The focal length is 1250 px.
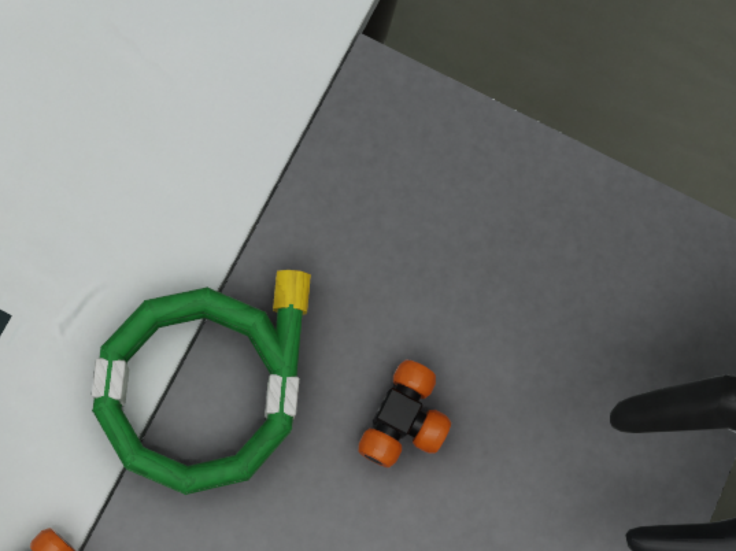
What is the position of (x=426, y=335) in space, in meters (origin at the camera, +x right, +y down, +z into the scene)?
(0.027, 0.027, 0.569)

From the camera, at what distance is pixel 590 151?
599 millimetres

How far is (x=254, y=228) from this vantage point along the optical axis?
1.911ft

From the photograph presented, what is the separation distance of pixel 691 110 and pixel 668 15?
11.7 centimetres

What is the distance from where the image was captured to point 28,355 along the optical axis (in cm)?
54.8

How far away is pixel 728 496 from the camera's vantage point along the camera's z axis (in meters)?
1.325

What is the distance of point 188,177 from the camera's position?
22.62 inches

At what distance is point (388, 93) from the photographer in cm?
59.4

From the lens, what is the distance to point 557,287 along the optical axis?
1.907 feet

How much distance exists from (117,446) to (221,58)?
190mm

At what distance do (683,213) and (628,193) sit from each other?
2.8 cm

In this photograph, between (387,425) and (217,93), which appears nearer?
(387,425)

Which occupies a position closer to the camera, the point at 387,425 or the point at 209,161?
the point at 387,425

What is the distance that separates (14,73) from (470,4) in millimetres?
918

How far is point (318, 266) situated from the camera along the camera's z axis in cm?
57.1

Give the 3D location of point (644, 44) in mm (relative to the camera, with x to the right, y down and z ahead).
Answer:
(316, -264, 1437)

